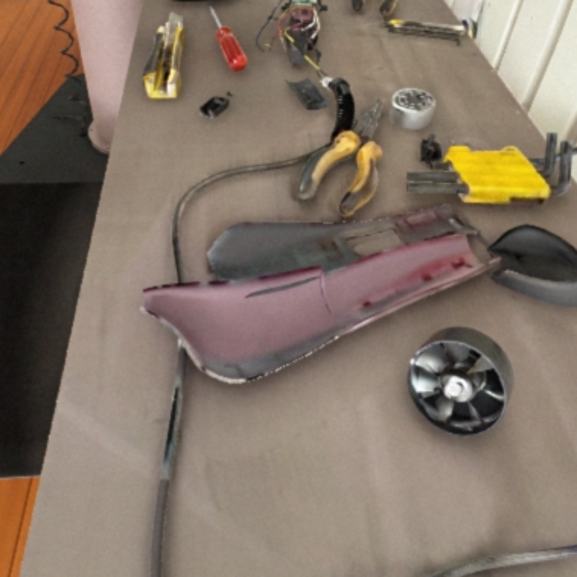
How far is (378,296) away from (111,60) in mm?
924

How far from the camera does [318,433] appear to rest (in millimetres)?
349

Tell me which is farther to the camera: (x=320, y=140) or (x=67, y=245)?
(x=67, y=245)

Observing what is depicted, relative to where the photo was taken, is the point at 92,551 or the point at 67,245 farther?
the point at 67,245

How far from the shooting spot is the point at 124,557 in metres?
0.303

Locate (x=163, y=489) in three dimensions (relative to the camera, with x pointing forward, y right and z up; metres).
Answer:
(0.318, -0.064, -0.100)

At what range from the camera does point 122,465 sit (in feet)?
1.083

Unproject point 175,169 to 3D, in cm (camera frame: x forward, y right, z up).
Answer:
(49.1, -9.7, 10.3)

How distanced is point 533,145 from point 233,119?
0.938 ft

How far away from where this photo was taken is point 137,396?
356 mm

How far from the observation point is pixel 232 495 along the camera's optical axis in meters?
0.324

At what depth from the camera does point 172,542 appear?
0.308 metres

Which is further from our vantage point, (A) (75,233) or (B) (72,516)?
(A) (75,233)

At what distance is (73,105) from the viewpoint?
138.3cm

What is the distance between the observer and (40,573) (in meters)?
0.296

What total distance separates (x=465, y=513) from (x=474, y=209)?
0.801ft

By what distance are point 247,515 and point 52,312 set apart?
514 millimetres
